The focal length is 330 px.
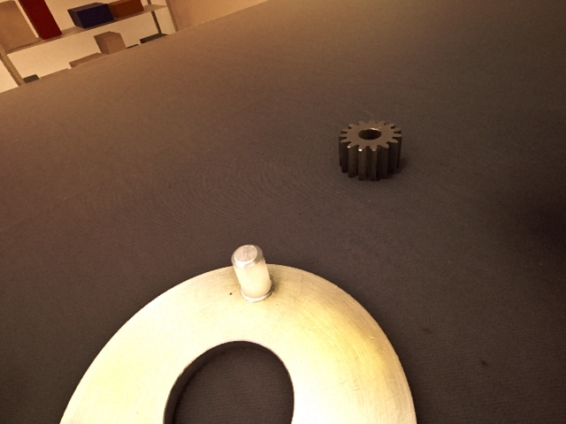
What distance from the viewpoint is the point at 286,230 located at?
8.09 inches

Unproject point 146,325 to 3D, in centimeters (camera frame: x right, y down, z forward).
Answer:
(-6.6, 5.5, 15.9)

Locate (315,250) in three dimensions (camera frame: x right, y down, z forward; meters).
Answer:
(0.018, 0.022, 0.190)

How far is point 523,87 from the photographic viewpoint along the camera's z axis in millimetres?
297

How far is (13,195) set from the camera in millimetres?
288

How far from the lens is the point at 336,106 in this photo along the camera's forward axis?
0.324 metres

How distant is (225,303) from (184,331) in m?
0.022

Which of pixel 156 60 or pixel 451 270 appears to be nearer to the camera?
pixel 451 270

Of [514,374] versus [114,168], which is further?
[114,168]

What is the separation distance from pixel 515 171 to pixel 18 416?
298mm

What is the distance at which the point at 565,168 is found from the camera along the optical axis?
0.210 m

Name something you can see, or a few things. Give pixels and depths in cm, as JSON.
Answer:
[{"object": "metal carrier plate", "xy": [294, 308], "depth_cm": 15.4}, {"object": "metal planetary gear", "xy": [382, 156], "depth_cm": 21.8}]

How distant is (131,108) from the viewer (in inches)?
15.93

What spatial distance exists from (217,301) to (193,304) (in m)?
0.012

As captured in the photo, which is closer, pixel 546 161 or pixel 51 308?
pixel 51 308

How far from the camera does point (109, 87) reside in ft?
1.585

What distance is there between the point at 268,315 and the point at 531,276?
0.126m

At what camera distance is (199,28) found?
2.279 feet
